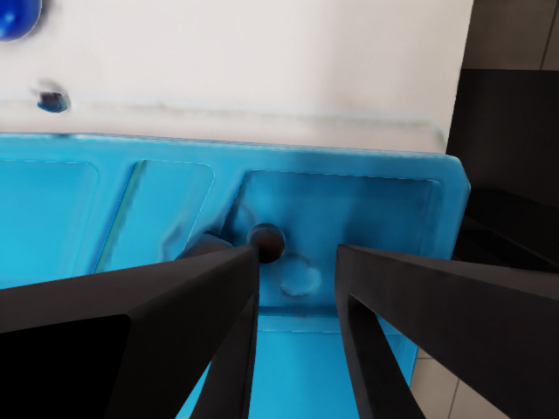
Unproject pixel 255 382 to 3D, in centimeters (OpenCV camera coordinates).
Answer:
(-0.8, 5.6, 9.4)

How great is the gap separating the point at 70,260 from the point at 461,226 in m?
0.723

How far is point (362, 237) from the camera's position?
0.079m

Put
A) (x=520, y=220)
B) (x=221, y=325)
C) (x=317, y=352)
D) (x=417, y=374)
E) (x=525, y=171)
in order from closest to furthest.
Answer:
(x=221, y=325), (x=317, y=352), (x=520, y=220), (x=525, y=171), (x=417, y=374)

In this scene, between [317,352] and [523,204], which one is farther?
[523,204]

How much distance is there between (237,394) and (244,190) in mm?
44

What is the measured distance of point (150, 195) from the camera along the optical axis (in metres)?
0.075

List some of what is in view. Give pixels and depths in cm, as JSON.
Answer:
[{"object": "small dark block", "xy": [49, 104], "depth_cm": 6.8}]

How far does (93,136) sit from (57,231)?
0.101ft

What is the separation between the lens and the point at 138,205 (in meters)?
0.075

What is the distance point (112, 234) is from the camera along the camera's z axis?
0.076 metres

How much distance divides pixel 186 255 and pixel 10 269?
2.15 inches

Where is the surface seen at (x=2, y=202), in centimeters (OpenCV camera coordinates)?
(-7.2, -0.2, 7.5)

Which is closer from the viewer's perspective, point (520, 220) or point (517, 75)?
point (520, 220)

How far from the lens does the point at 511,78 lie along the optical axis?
54.5 cm

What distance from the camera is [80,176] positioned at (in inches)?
2.88

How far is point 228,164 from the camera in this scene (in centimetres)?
6.8

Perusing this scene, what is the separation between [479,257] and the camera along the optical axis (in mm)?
559
